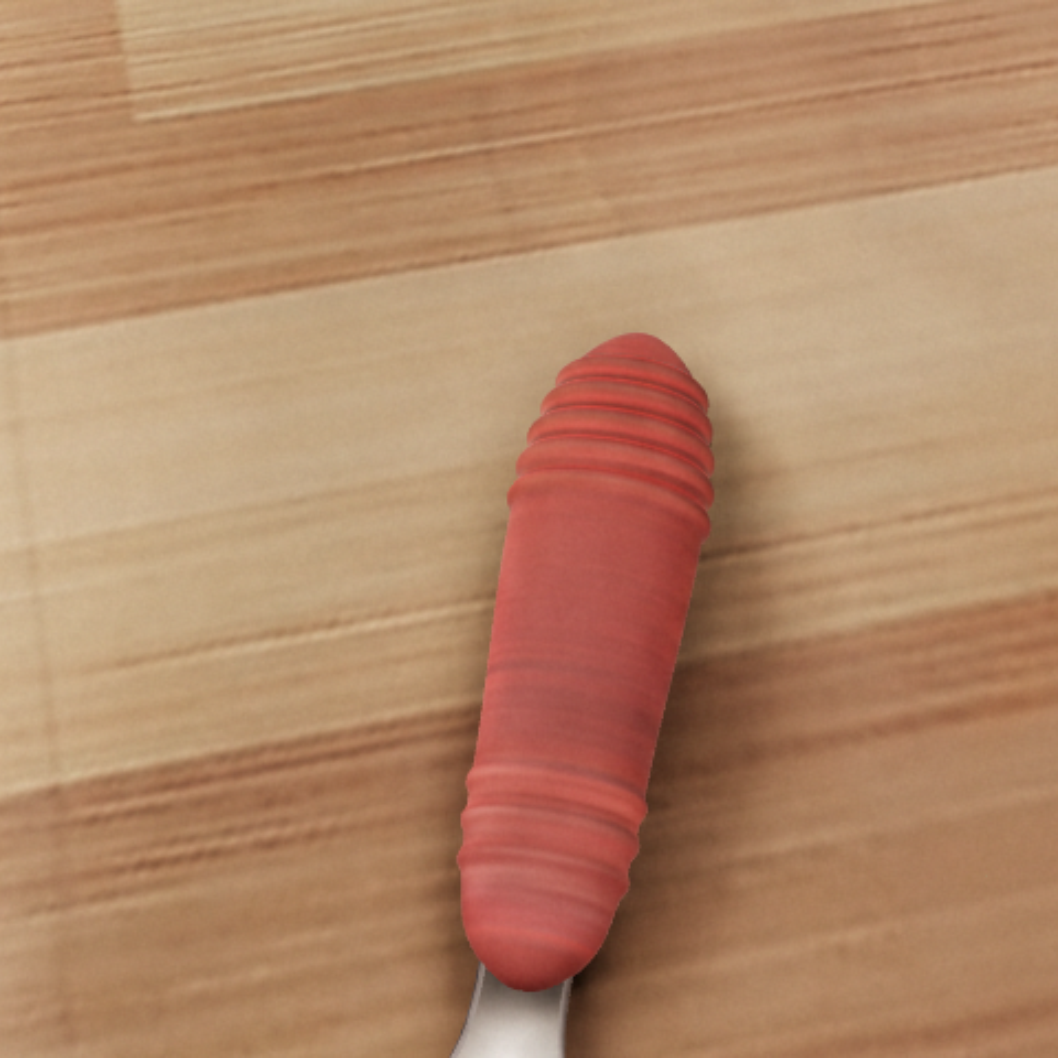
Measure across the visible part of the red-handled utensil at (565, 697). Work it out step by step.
Real size ≈ 1.9 cm
Edges: (485, 686), (663, 712)
Size in pixels = √((663 − 485)² + (712 − 686)²) = 180 px
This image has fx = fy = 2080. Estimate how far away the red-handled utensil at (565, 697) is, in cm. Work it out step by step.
Depth = focal length × real size / size in pixels = 2080 × 1.9 / 180 = 22.0 cm
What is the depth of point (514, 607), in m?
0.219
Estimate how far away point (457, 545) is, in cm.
24.0
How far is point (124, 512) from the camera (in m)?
0.241
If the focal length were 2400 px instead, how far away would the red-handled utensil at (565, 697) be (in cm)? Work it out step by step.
Depth = focal length × real size / size in pixels = 2400 × 1.9 / 180 = 25.3 cm
